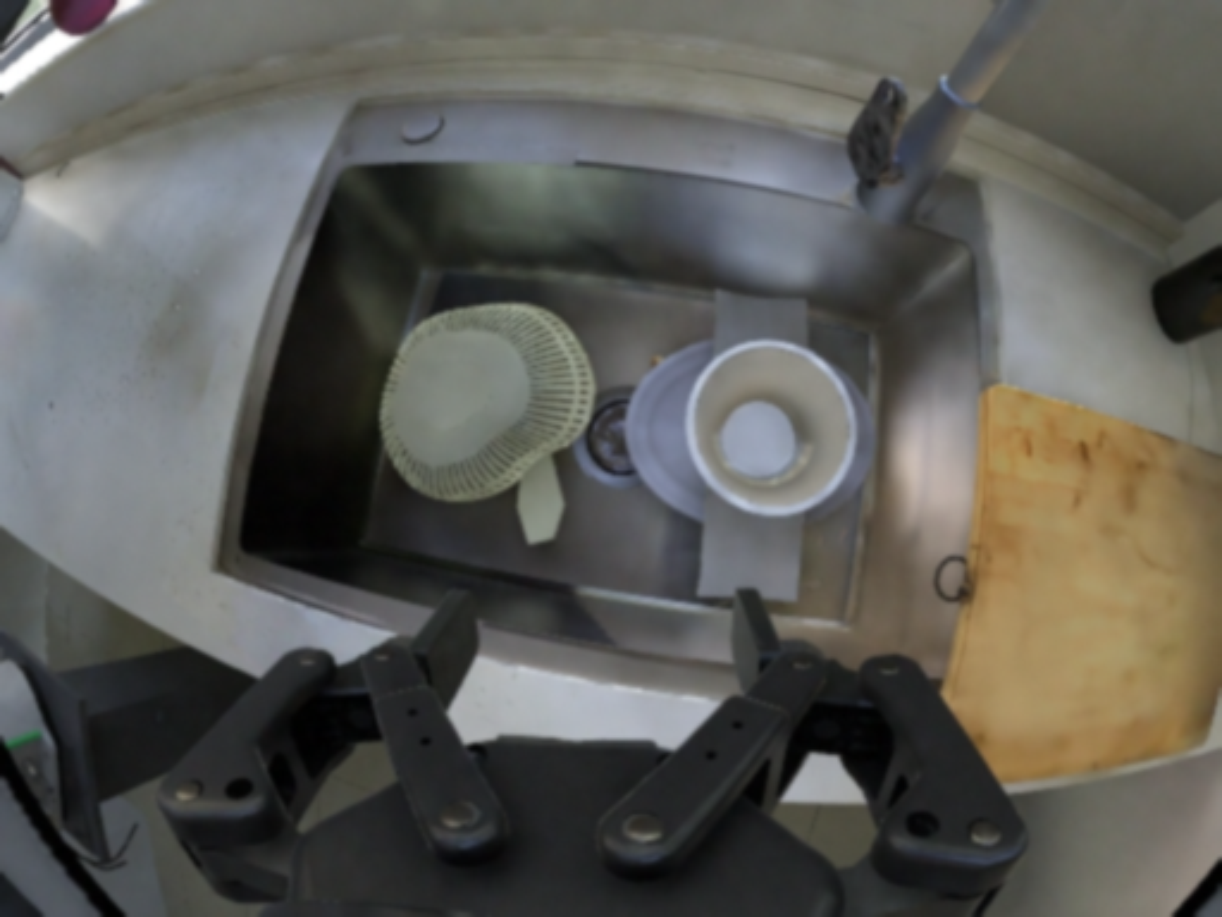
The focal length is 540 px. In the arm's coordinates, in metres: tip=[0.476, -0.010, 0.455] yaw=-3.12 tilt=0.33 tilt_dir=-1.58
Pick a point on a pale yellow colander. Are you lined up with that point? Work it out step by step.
Pale yellow colander: pixel (468, 390)
Going straight down, the gripper lands at: (630, 549)
Offset right in the picture ≈ -0.136 m
Offset up in the picture ≈ 0.142 m
Picture right, in the arm's axes = (cos(yaw), sin(yaw)) = (cos(-3.12), sin(-3.12)) = (-1.000, -0.022)
Picture up, in the arm's axes = (-sin(yaw), cos(yaw)) = (0.022, -1.000)
Move = offset right × picture right + offset up × picture up = -0.136 × (-1.000, -0.022) + 0.142 × (0.022, -1.000) = (0.139, -0.139) m
Target = tip + move = (0.476, -0.010) + (0.139, -0.139) = (0.615, -0.149) m
Length of the move = √(0.139² + (-0.139)²) = 0.197 m
Lined up (within 0.02 m)? 0.197 ≥ 0.02, so no
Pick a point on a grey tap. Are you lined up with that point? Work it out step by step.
Grey tap: pixel (917, 158)
Going straight down, the gripper lands at: (630, 549)
Offset right in the picture ≈ 0.209 m
Offset up in the picture ≈ 0.263 m
Picture right, in the arm's axes = (cos(yaw), sin(yaw)) = (cos(-3.12), sin(-3.12)) = (-1.000, -0.022)
Picture up, in the arm's axes = (-sin(yaw), cos(yaw)) = (0.022, -1.000)
Move = offset right × picture right + offset up × picture up = 0.209 × (-1.000, -0.022) + 0.263 × (0.022, -1.000) = (-0.203, -0.268) m
Target = tip + move = (0.476, -0.010) + (-0.203, -0.268) = (0.273, -0.278) m
Length of the move = √((-0.203)² + (-0.268)²) = 0.336 m
Lined up (within 0.02 m)? 0.336 ≥ 0.02, so no
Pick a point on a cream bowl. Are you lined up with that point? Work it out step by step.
Cream bowl: pixel (788, 411)
Going straight down, the gripper lands at: (630, 549)
Offset right in the picture ≈ 0.159 m
Offset up in the picture ≈ 0.133 m
Picture right, in the arm's axes = (cos(yaw), sin(yaw)) = (cos(-3.12), sin(-3.12)) = (-1.000, -0.022)
Picture up, in the arm's axes = (-sin(yaw), cos(yaw)) = (0.022, -1.000)
Move = offset right × picture right + offset up × picture up = 0.159 × (-1.000, -0.022) + 0.133 × (0.022, -1.000) = (-0.156, -0.136) m
Target = tip + move = (0.476, -0.010) + (-0.156, -0.136) = (0.320, -0.146) m
Length of the move = √((-0.156)² + (-0.136)²) = 0.207 m
Lined up (within 0.02 m)? 0.207 ≥ 0.02, so no
